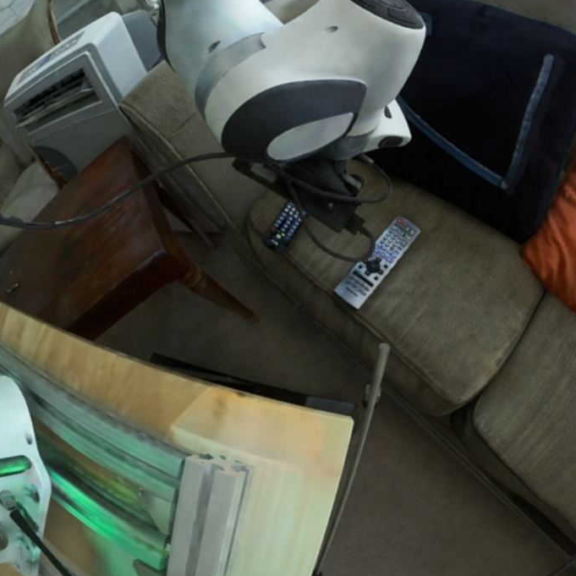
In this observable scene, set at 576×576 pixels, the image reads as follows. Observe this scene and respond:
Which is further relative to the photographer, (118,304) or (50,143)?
(50,143)

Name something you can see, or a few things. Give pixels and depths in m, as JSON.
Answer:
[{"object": "silver remote", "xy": [362, 282], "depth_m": 0.498}, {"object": "black remote", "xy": [271, 238], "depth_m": 0.550}]

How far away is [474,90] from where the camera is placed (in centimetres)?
34.9

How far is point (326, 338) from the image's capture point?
939 millimetres

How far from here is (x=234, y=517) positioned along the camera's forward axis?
170 millimetres

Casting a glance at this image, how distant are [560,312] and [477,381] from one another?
0.668 feet

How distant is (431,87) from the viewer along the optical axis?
38.9 cm

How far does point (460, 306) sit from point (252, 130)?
1.422ft

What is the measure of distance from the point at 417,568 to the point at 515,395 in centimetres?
72.5

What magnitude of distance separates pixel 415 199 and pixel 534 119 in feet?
0.883

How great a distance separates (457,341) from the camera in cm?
44.7

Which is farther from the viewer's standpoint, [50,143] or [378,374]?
[50,143]

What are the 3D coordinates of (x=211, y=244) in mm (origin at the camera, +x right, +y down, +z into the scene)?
(-274, -158, 1090)

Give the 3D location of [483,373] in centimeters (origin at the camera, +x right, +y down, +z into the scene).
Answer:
(31.4, 13.4, 42.2)

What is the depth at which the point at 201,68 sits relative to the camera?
0.172 m

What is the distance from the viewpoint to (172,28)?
0.172m

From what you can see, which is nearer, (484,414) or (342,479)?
(484,414)

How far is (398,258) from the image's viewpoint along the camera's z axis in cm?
50.3
